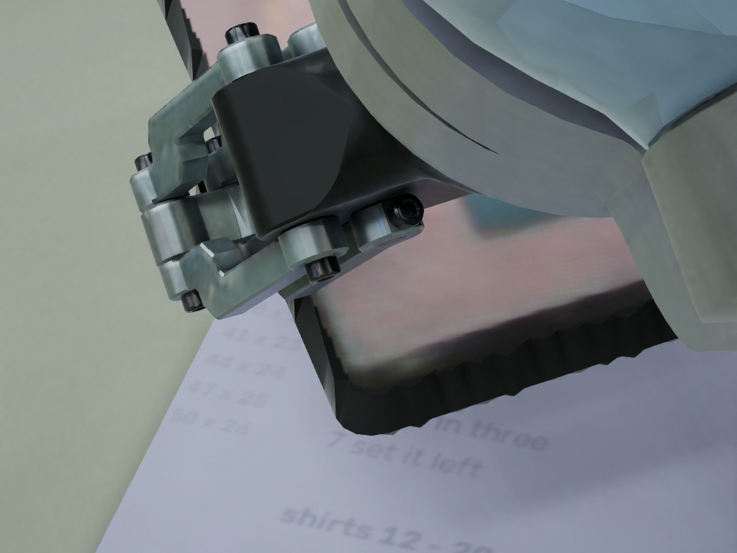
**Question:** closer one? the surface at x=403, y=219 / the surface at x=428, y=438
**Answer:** The surface at x=403, y=219.

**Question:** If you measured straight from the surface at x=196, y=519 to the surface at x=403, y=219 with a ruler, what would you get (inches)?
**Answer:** 6.5 inches.

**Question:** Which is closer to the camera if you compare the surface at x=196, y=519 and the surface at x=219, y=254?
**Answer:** The surface at x=219, y=254.

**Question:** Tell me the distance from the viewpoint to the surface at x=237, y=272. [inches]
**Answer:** 16.4 inches.

